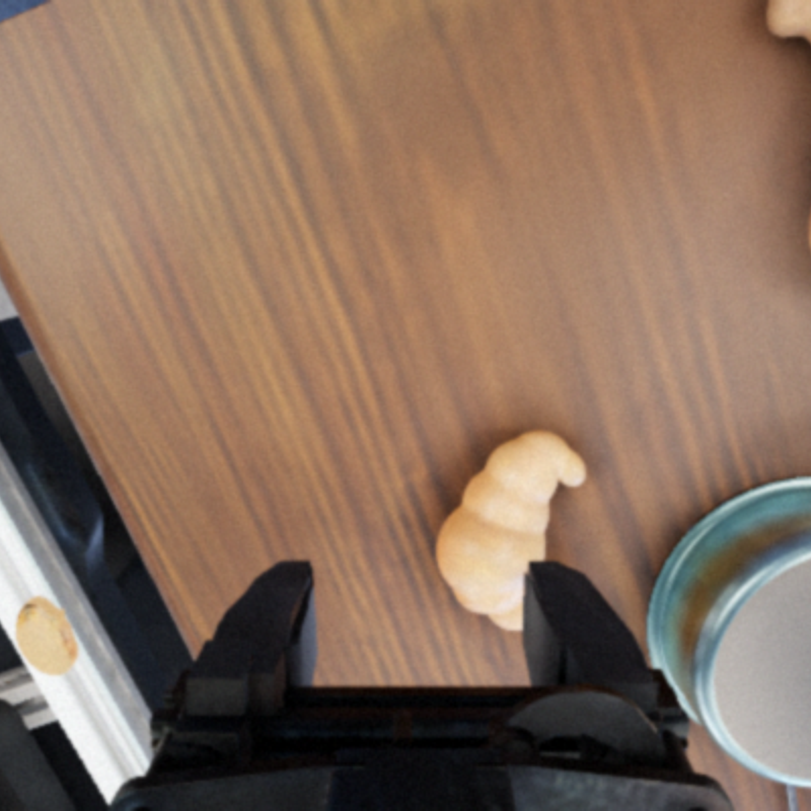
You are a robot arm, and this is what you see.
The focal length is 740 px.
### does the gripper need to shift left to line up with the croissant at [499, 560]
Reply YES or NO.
NO

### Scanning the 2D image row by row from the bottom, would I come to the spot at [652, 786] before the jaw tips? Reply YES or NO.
YES

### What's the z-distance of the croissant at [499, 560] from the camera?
8.3 inches

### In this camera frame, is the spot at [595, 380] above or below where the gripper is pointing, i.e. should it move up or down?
up

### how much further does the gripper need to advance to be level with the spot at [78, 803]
4.5 inches

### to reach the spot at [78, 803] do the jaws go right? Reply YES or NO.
NO

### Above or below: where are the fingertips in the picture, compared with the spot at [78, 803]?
above

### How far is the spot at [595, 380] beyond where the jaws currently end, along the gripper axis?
2.3 inches

